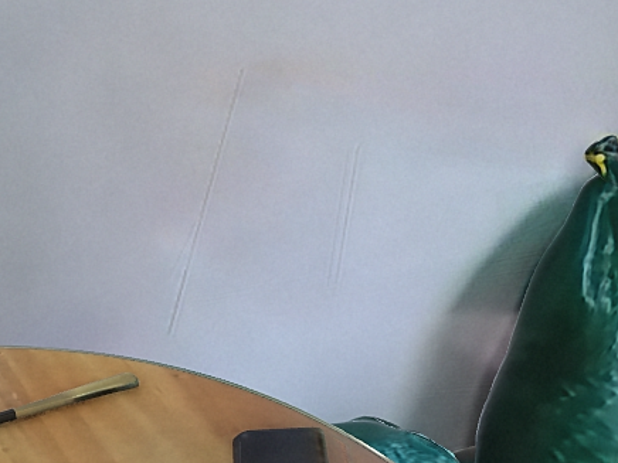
[request] Relative to the camera, is the small knife @ x=101, y=388 farther off than the point at x=573, y=324?
[reply] no
[request] Find the distance between the point at x=224, y=414 and the camera. Report lengths in feet. No need to be exact.
[reply] 3
[request] Quick one: depth of the point at x=33, y=351? Report lengths in feet. No need to be exact.
[reply] 3
[request] Depth estimate for the point at x=586, y=162, please. Report lengths in feet. No need to be exact.
[reply] 6
[request] From where this photo was taken, how far away is the point at x=210, y=387? Report lengths in feet. No need to be exact.
[reply] 3
[request] Tell me how far it is between the point at x=573, y=324 and the point at x=224, y=414. Report lengths in feet. No need to be exact.
[reply] 3
[request] Along the viewing direction, how far away is the point at x=594, y=412? Report lengths in feet. No need to be exact.
[reply] 5
[request] How far does the point at x=543, y=346 lie from the point of view of this shot? Report lengths in feet. No need to be exact.
[reply] 6
